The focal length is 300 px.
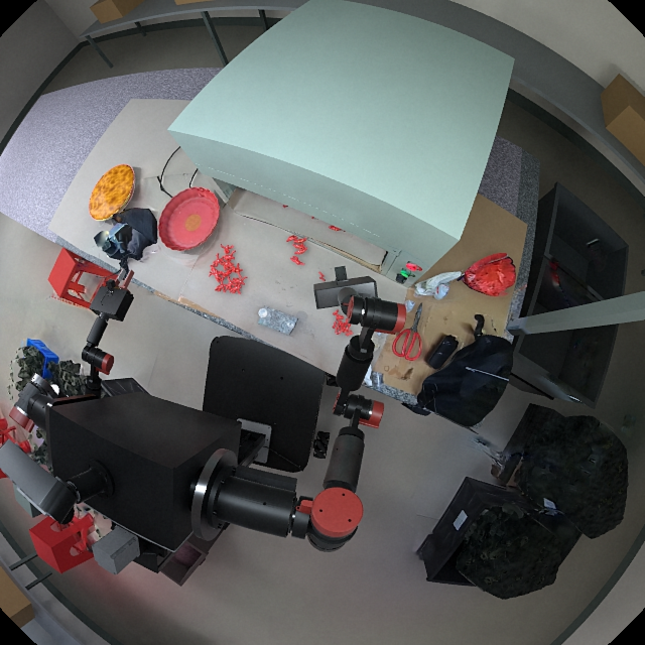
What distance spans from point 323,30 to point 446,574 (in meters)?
2.521

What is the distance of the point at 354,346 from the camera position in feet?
1.851

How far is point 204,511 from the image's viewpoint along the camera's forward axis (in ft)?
1.139

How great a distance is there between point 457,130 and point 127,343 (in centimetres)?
209.5

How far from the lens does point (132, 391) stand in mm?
1545

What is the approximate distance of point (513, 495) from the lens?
54.32 inches

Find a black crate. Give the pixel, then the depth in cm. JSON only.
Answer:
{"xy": [454, 522], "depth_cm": 132.5}

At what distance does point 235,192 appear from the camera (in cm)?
90.8

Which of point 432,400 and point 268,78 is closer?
point 268,78

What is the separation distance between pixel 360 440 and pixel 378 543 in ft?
4.899

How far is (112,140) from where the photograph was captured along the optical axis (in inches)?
42.05

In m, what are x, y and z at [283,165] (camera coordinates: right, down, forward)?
(-0.077, -0.311, 0.530)

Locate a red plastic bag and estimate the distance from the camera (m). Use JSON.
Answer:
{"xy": [498, 274], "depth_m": 0.836}

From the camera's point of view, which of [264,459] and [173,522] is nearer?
[173,522]

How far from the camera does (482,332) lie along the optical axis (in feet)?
2.728

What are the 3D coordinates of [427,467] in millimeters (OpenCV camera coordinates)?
(618, 849, 1526)

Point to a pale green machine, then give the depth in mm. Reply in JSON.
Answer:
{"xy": [336, 109], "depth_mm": 517}

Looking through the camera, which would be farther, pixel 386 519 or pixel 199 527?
pixel 386 519

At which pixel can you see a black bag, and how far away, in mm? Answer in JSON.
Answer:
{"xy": [471, 370], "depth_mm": 793}

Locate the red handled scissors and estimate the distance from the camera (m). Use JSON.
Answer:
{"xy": [406, 341], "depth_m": 0.875}

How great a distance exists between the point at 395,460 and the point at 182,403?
4.329 ft

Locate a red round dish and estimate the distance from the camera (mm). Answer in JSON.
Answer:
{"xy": [190, 207], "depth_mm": 978}

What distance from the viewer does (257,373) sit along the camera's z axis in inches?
52.10
